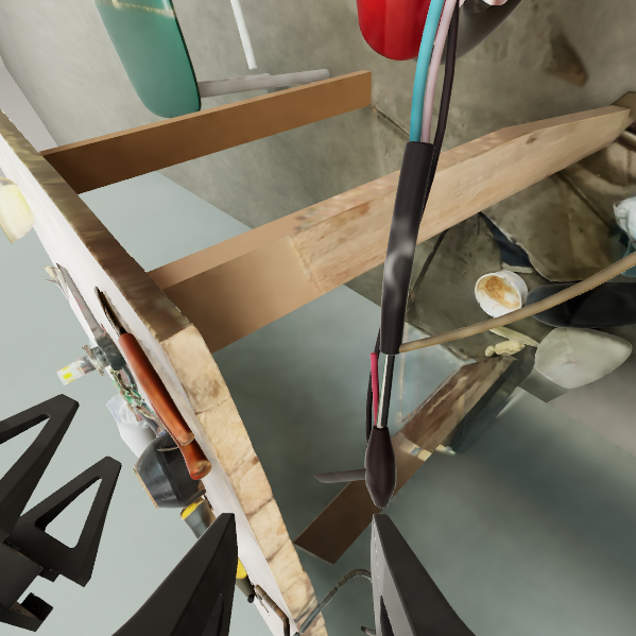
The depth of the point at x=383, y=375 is 4.9 in.
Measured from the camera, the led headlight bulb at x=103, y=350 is 22.4 in away.
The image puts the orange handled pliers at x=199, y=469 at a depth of 11.4 in.
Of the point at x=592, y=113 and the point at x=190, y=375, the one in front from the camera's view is the point at x=190, y=375.
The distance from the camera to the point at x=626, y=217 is 31.1 in.
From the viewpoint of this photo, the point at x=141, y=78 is 47.2 in away.
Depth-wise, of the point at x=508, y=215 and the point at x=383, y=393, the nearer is the point at x=383, y=393.
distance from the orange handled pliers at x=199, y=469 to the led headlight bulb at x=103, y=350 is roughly 13.9 in
